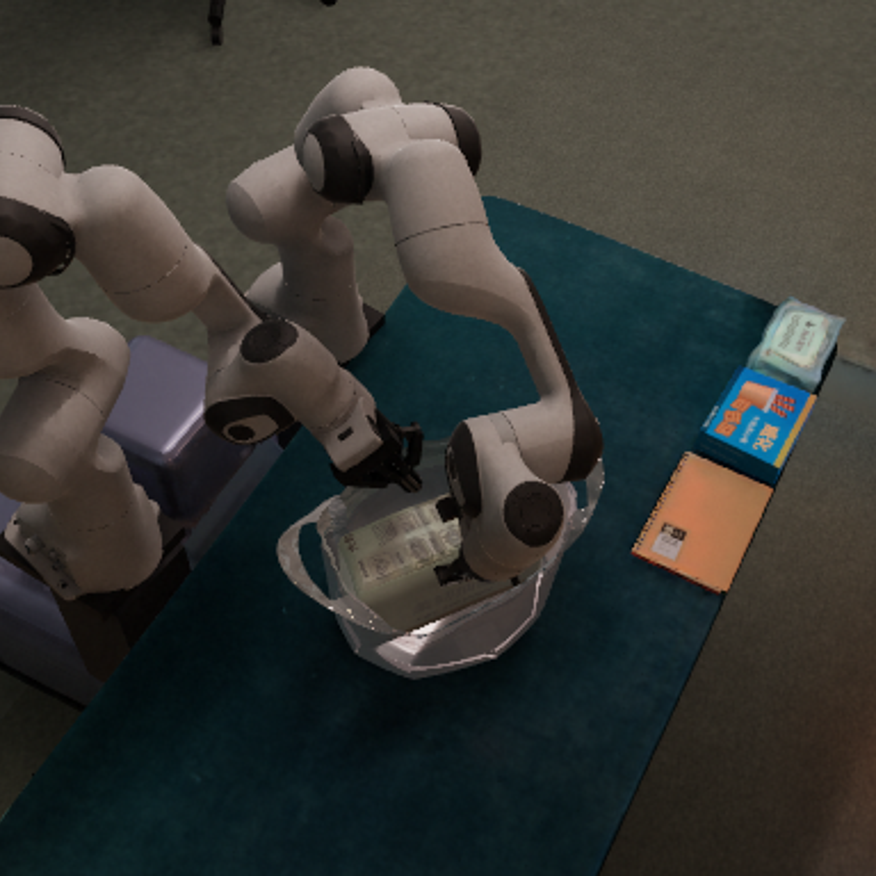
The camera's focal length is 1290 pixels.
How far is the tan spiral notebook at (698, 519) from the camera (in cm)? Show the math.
Physical size ≈ 14.9 cm
Edges: (659, 501), (748, 543)
Size in the image = √((748 − 659)² + (543 − 501)²) = 98 px
Distance from the camera = focal length × physical size / size in the image = 1290 × 14.9 / 98 = 196.1 cm
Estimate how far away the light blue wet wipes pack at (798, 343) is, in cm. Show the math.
Physical size ≈ 11.4 cm
Edges: (764, 329), (827, 356)
Size in the image = √((827 − 764)² + (356 − 329)²) = 69 px
Distance from the camera = focal length × physical size / size in the image = 1290 × 11.4 / 69 = 213.1 cm
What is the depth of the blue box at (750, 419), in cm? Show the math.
Physical size ≈ 13.9 cm
Edges: (716, 404), (795, 440)
Size in the image = √((795 − 716)² + (440 − 404)²) = 87 px
Distance from the camera = focal length × physical size / size in the image = 1290 × 13.9 / 87 = 206.1 cm
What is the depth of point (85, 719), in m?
1.711
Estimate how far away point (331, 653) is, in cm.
180.2
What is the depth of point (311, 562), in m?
1.884
